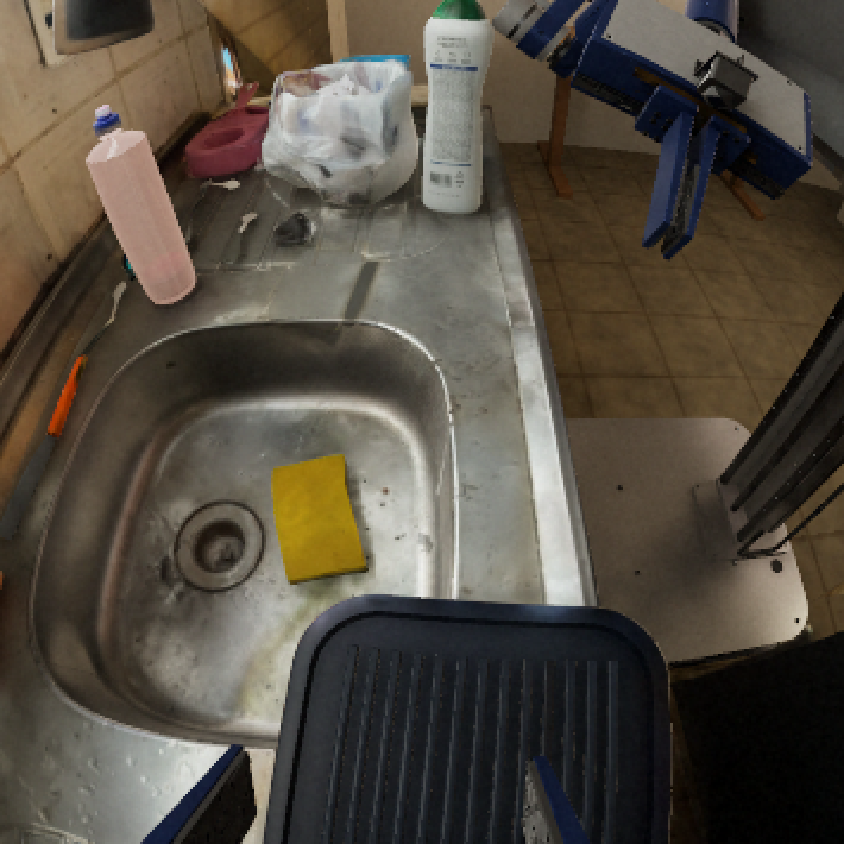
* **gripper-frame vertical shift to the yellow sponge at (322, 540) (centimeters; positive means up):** 4.1
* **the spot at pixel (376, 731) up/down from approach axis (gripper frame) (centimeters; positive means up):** -4.0
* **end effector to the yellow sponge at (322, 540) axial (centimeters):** 30.3
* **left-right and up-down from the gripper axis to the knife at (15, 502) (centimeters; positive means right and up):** (-34.6, 6.5)
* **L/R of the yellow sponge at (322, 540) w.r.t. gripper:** left
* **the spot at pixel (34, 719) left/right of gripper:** left
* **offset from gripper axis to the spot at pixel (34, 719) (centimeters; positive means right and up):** (-26.8, -8.4)
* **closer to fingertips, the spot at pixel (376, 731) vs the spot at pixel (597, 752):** spot at pixel (376, 731)
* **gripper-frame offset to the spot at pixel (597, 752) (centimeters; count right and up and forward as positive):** (10.0, -5.3, 10.9)
